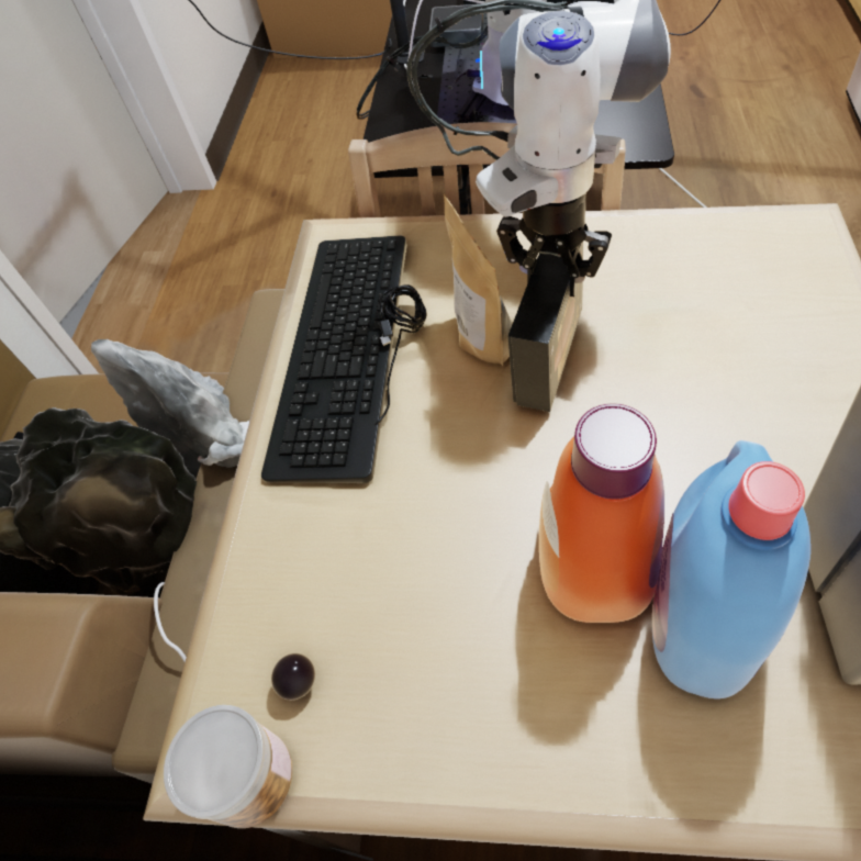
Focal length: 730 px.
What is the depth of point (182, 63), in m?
2.403
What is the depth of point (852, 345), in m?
1.017
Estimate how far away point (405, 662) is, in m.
0.800
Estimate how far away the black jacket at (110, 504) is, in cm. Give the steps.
Actual size ≈ 24.0 cm
Edges: (20, 471), (186, 532)
Apparent size = √((186 - 20)² + (532 - 471)²) = 177 px
Distance from the camera = focal length × actual size / apparent size = 730 × 24.0 / 177 = 99.0 cm
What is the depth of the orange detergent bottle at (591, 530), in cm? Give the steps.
Actual size ≈ 12.3 cm
Edges: (539, 525), (663, 537)
Apparent size = √((663 - 539)² + (537 - 525)²) = 125 px
Distance from the camera = focal length × actual size / apparent size = 730 × 12.3 / 125 = 71.8 cm
